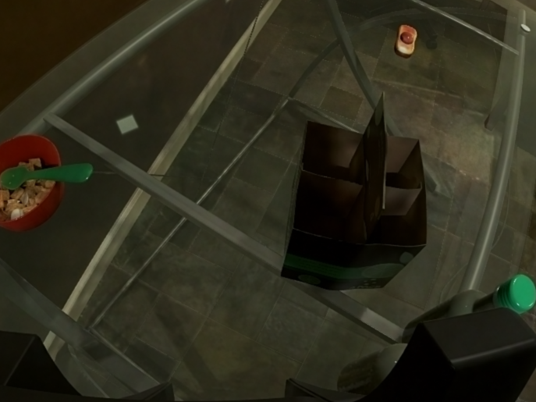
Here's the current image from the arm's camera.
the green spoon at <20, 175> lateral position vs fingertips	0.24 m to the left
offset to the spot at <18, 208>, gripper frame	0.24 m to the left, 0.04 m down and 0.27 m forward
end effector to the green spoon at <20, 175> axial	0.30 m
